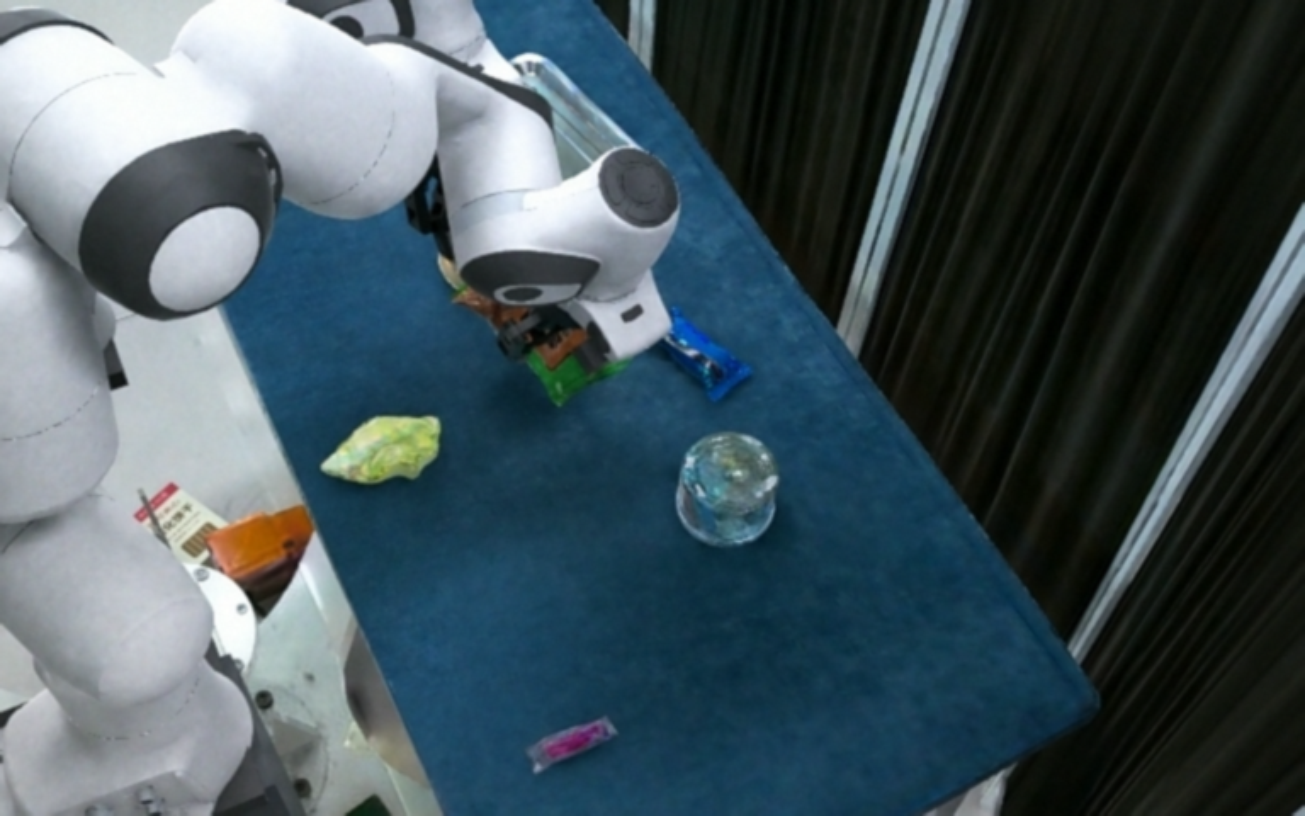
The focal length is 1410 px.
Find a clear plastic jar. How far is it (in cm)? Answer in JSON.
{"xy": [721, 488], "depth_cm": 138.1}
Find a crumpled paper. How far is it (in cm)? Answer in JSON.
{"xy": [378, 441], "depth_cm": 142.7}
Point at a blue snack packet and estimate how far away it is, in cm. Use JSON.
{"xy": [682, 339], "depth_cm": 152.6}
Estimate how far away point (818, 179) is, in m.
1.744
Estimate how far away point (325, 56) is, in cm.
82.7
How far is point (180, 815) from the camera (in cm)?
121.4
